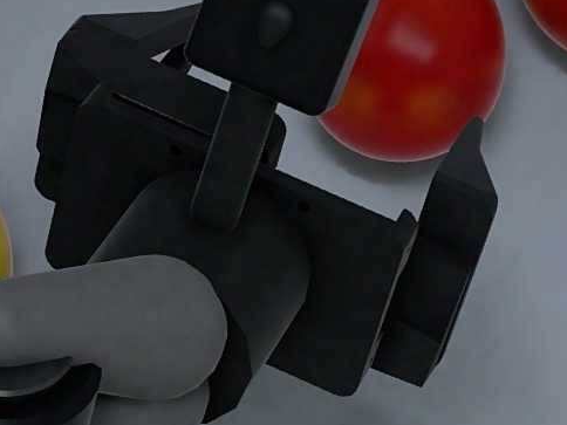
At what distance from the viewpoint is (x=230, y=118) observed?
2.421 ft

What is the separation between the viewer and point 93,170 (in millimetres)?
791

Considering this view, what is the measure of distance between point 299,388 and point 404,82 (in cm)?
11.7

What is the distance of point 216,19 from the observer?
728 mm

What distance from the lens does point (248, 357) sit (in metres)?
0.75

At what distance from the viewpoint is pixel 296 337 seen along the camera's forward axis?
0.80 meters

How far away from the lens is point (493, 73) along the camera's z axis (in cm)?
92.1

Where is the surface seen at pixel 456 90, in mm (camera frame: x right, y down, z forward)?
(58, -41, 910)

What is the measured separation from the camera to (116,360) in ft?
2.34

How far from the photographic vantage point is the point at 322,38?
2.369 feet

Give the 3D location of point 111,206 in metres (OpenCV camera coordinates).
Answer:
(-0.050, -0.002, 0.796)

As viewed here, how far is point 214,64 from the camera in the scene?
28.73 inches

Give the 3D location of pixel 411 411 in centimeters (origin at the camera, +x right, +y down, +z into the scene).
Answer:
(4.4, 6.9, 94.5)

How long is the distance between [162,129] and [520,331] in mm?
219

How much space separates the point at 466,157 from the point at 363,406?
16.3 centimetres
